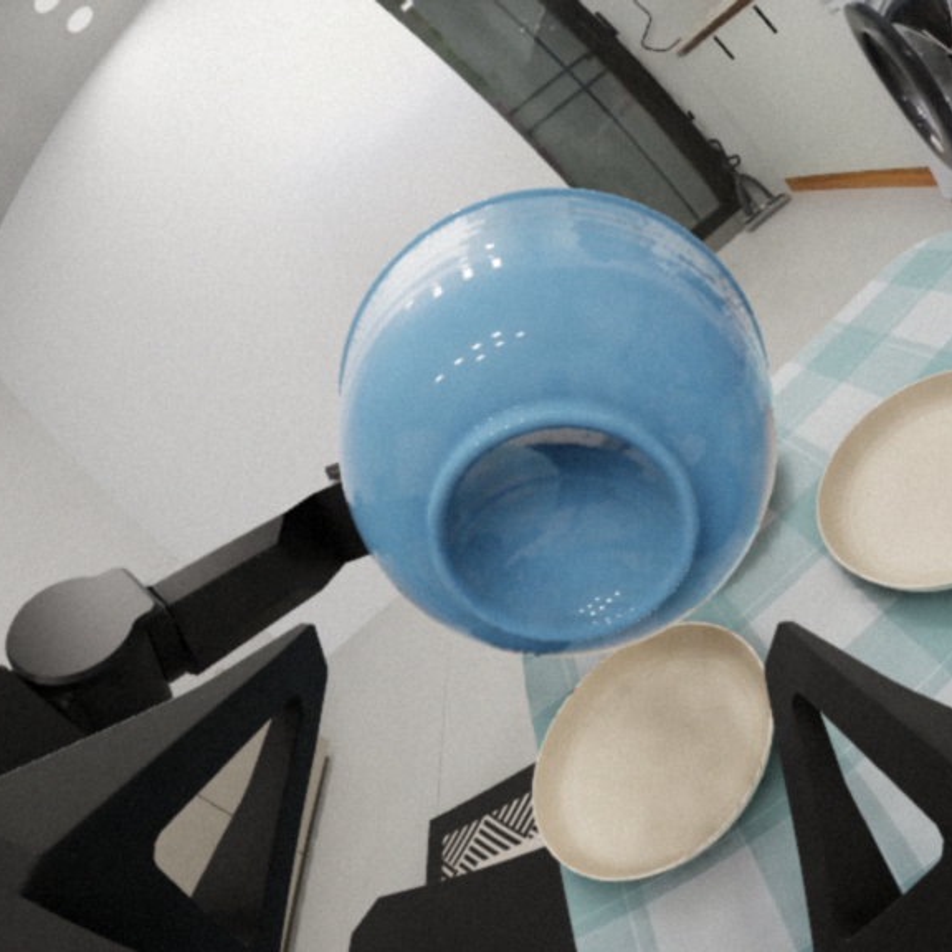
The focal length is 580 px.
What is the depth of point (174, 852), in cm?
103.5
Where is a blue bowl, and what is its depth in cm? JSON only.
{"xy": [633, 435], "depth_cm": 12.8}
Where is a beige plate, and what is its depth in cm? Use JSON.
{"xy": [632, 800], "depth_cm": 35.7}
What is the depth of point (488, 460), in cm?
13.5
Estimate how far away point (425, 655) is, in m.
1.824
